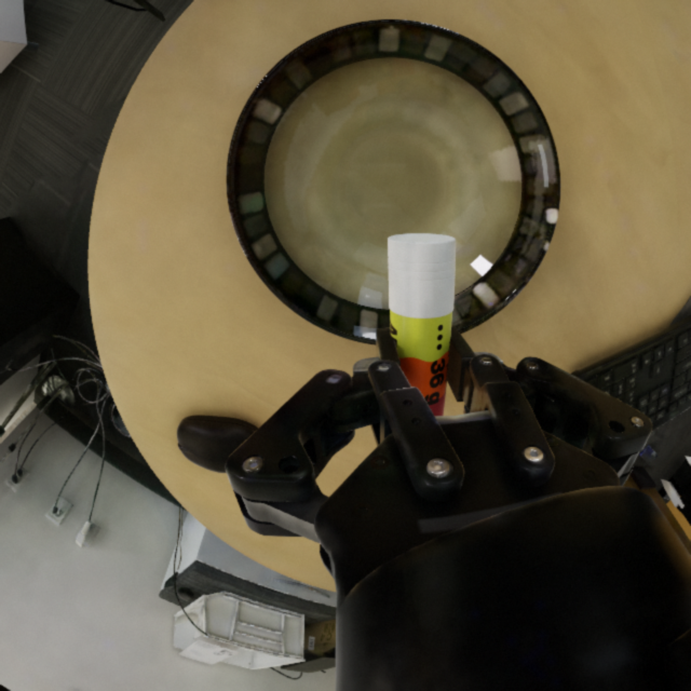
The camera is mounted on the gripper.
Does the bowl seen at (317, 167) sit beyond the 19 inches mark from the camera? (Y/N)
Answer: N
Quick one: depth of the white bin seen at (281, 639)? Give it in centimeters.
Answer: Its depth is about 81 centimeters.
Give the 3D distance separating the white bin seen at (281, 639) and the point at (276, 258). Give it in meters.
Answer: It's about 1.17 meters.
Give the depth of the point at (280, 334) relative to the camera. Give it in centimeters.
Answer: 28 centimeters, roughly.
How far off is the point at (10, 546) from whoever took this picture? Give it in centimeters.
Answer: It's roughly 66 centimeters from the lens.
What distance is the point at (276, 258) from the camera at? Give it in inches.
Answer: 8 inches or so.
